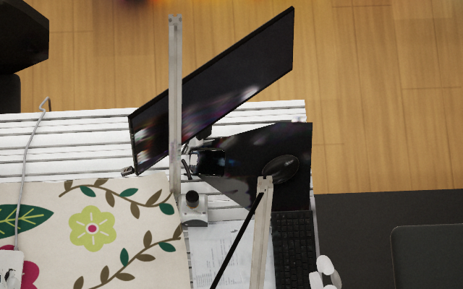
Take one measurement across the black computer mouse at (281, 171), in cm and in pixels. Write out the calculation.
Actual size ~ 6.5 cm
Opposite edges: (275, 158), (286, 180)
Size in the image = sqrt((286 - 275)**2 + (180 - 158)**2) = 25 px
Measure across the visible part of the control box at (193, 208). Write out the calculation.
Actual size ~ 7.6 cm
Opposite edges: (177, 208), (207, 208)
Size in the image = 207 - 177 = 30 px
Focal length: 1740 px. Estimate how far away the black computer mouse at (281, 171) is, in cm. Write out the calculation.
Distance = focal length * actual size / size in the image = 1740 * 6.5 / 25 = 452.4 cm
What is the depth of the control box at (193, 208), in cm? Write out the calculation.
Distance = focal length * actual size / size in the image = 1740 * 7.6 / 30 = 440.8 cm
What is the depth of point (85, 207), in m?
4.455
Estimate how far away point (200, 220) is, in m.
4.406
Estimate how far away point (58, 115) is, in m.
4.576
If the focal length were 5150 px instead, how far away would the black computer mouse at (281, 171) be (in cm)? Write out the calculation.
Distance = focal length * actual size / size in the image = 5150 * 6.5 / 25 = 1339.0 cm
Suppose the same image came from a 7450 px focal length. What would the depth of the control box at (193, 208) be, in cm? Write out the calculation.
Distance = focal length * actual size / size in the image = 7450 * 7.6 / 30 = 1887.3 cm
